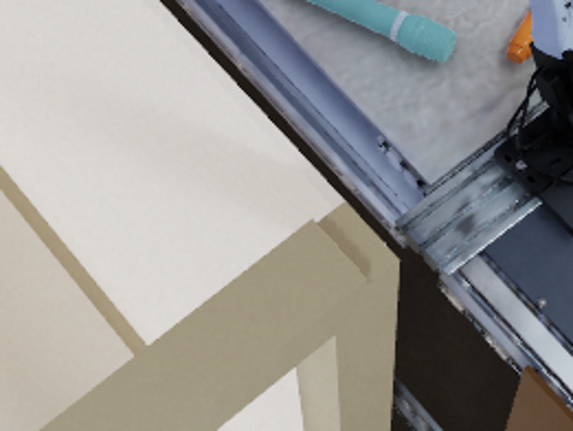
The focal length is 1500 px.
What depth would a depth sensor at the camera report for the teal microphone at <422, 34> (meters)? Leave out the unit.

1.72

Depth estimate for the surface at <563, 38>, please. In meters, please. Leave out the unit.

1.54

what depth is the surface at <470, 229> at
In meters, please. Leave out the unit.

1.66

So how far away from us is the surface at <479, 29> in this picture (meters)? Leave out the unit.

1.77

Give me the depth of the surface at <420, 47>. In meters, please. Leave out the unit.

1.72

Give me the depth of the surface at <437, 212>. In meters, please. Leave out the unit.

1.67

